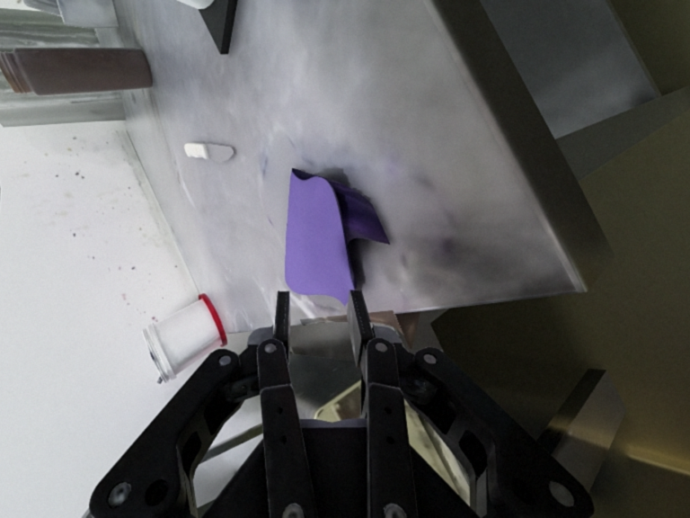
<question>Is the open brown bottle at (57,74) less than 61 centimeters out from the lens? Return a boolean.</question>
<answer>True</answer>
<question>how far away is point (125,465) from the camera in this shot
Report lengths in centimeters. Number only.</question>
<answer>7.1</answer>
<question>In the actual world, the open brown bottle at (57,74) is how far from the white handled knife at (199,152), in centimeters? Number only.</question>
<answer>25.1</answer>
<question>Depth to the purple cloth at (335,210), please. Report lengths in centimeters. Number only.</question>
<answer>17.6</answer>
